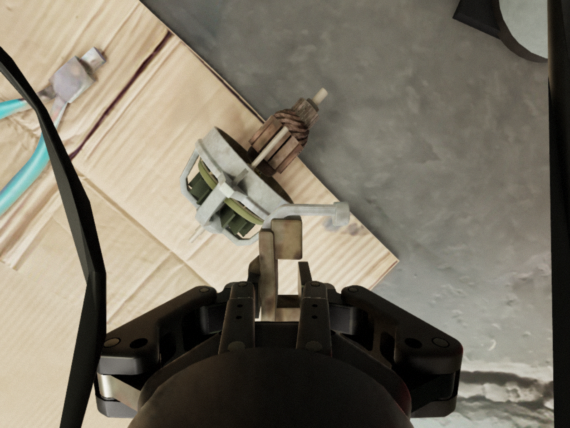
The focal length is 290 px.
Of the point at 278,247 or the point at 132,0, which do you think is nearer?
the point at 278,247

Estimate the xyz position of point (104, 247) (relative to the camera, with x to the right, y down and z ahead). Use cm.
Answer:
(-21.1, 3.9, 33.9)

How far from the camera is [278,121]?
0.791 ft

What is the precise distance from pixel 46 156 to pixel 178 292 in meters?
0.206

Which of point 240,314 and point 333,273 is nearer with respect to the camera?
point 240,314

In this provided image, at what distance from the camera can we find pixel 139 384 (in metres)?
0.096

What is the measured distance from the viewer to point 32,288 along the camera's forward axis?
351 millimetres

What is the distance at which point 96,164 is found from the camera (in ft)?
1.047

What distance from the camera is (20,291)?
0.351 m

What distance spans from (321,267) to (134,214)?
225 mm

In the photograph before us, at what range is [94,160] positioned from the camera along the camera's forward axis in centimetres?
31.8

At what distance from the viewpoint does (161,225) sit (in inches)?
13.14

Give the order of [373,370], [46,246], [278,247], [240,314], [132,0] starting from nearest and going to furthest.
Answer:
[373,370]
[240,314]
[278,247]
[132,0]
[46,246]

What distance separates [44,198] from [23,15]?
7.27 inches

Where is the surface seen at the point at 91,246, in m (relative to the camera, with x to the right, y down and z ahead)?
(-0.062, 0.010, 0.093)

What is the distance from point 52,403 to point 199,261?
0.950 feet

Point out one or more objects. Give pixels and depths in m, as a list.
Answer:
- rotor (250, 183): 0.218 m
- teal handled pliers (76, 73): 0.292 m
- motor bracket (275, 227): 0.167 m

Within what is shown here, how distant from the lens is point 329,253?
341 millimetres
